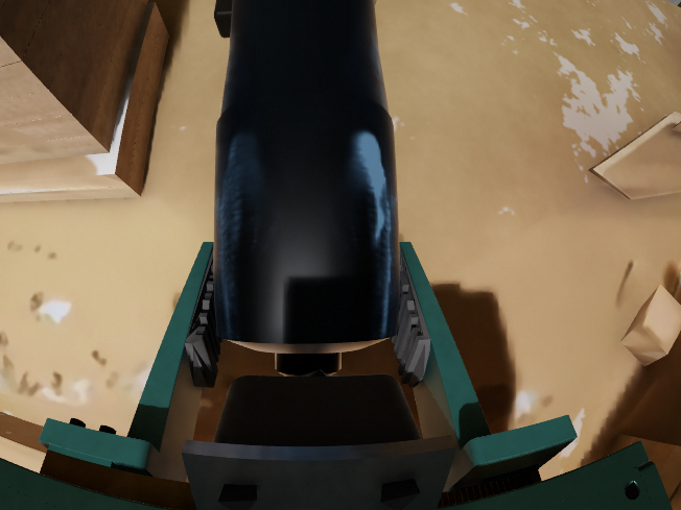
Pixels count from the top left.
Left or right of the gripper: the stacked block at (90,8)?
For the stacked block at (90,8), it's left.
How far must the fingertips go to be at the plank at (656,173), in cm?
27.2cm away.
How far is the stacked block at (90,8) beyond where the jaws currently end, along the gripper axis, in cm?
Something like 6.0cm.
